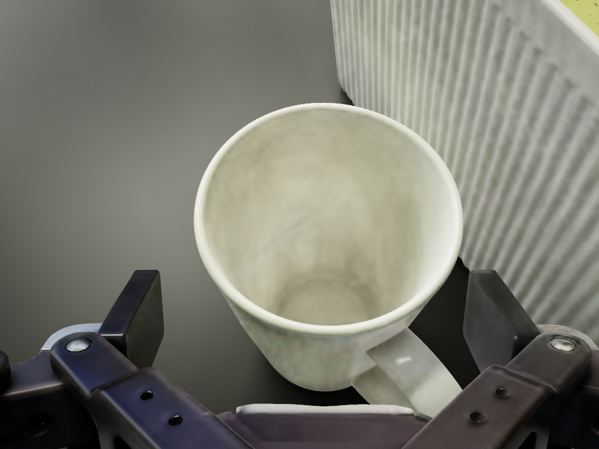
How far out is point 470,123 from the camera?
0.709 feet

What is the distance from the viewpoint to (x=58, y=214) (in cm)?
31.5

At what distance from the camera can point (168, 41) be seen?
1.238 ft

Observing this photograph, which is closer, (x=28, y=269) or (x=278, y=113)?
(x=278, y=113)

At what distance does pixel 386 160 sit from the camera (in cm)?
21.2

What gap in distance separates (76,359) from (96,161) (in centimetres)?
23.0

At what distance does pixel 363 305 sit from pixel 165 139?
14.8 cm

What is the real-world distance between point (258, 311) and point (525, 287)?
0.120 meters

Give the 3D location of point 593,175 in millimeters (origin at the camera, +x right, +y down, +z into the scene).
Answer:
(80, -13, 164)

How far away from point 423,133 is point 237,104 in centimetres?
13.1

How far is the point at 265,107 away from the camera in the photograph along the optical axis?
34.8 centimetres

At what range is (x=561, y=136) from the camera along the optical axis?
0.169 m

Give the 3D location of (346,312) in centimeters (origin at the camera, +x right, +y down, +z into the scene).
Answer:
(2.2, 4.1, 27.8)

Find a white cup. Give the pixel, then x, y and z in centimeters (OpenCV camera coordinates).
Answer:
[329, 207], at (1.2, -0.7, 24.9)

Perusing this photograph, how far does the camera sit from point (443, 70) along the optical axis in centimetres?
21.7

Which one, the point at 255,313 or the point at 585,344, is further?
the point at 255,313

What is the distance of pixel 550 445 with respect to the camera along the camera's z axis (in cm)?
13.0

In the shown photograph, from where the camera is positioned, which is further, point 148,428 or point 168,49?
point 168,49
